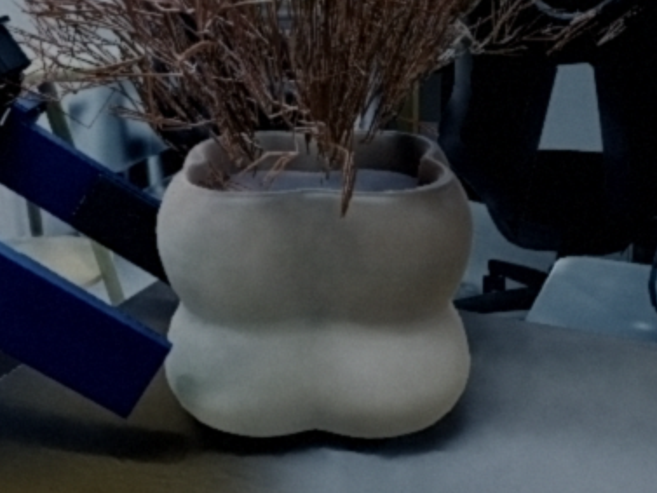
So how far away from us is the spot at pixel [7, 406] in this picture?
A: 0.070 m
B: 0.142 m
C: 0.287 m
C: 0.287 m
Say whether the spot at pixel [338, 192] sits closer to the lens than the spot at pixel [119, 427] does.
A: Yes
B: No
A: Yes
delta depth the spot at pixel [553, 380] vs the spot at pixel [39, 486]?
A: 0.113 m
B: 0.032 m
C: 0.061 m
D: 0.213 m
C: 0.061 m
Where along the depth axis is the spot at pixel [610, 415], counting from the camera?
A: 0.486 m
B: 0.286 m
B: 0.286 m
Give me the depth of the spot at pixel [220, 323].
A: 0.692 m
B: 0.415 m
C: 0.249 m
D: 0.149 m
C: 0.249 m
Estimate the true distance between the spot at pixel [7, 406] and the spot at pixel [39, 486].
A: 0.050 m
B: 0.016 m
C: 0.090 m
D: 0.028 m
A: 0.050 m
